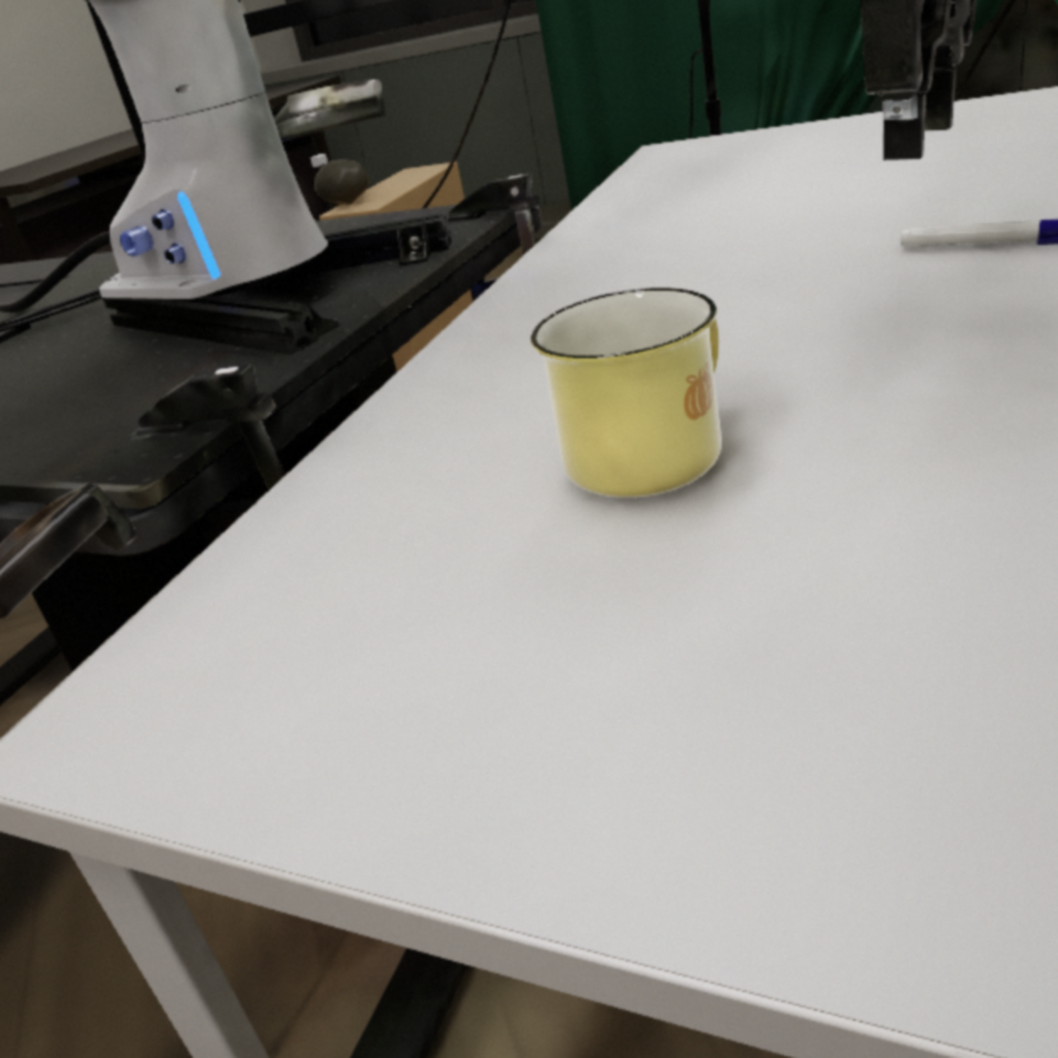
the yellow cup span across - 8.5 cm
deeper of the white marker at (x=962, y=235) and the yellow cup - the white marker
spatial distance the white marker at (x=962, y=235) to the yellow cup at (x=610, y=445) - 41.5 cm
